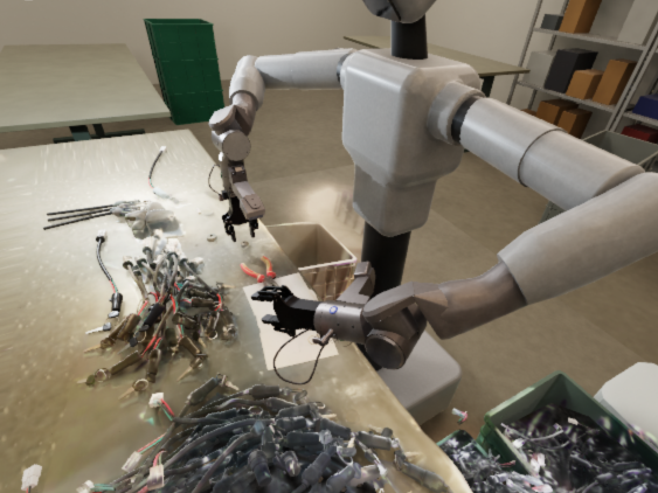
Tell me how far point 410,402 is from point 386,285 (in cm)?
45.0

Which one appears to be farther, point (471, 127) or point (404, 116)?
point (404, 116)

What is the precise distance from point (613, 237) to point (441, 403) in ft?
3.629

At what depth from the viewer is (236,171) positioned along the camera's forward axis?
0.884 m

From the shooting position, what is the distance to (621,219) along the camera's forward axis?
37.9 centimetres

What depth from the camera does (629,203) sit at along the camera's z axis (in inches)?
14.98

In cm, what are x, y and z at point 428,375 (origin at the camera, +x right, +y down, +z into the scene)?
(36.1, 46.6, 127.2)

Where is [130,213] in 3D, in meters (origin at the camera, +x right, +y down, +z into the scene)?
(-0.570, -0.092, 1.112)

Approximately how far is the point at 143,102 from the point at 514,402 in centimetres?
229.5

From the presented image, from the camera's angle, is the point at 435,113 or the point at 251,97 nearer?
the point at 435,113

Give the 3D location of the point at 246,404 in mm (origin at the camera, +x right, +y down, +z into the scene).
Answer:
(-147, 286, 651)

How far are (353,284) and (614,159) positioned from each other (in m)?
0.388

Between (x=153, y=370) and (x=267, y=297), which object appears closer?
(x=267, y=297)

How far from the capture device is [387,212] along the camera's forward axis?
0.862 m

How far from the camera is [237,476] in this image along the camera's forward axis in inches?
19.35

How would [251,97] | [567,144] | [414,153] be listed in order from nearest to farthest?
[567,144]
[414,153]
[251,97]

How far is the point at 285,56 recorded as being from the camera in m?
1.016

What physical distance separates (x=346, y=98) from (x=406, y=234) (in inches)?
14.02

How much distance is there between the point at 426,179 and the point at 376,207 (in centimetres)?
13.6

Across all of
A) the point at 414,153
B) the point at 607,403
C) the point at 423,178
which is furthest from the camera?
the point at 607,403

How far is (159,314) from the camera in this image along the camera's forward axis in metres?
0.783

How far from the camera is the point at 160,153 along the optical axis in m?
1.545

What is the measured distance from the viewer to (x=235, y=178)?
89.8 cm
